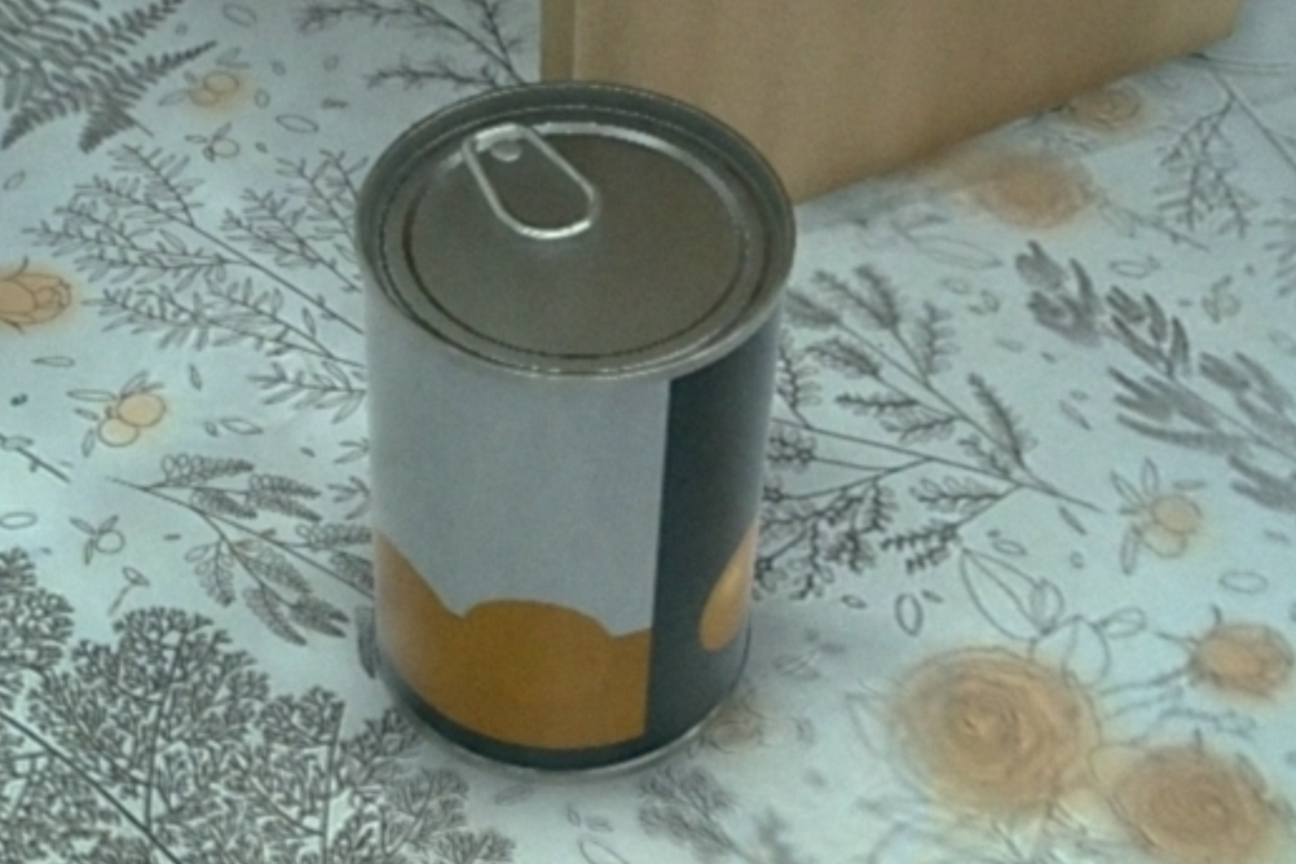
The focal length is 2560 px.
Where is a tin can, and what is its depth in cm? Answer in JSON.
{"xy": [513, 475], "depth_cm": 42.5}
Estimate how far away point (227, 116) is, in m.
0.617
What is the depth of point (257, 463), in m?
0.537
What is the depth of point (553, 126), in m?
0.457
